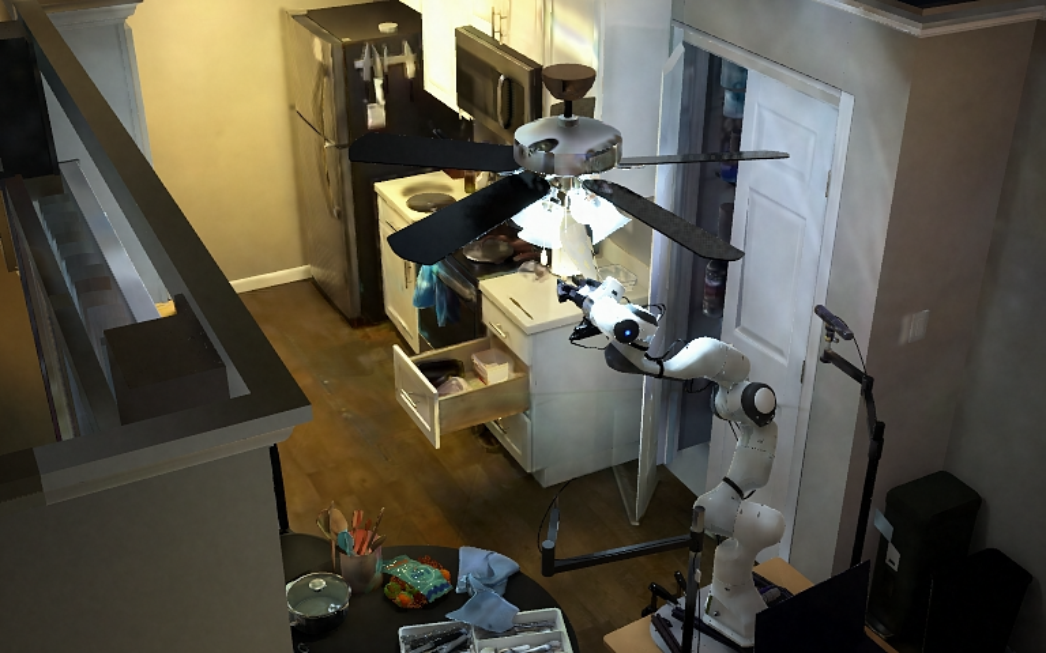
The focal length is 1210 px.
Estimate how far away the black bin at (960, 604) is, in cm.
441.9
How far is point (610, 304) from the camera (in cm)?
320.0
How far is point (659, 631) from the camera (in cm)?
348.2
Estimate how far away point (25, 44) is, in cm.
341.1
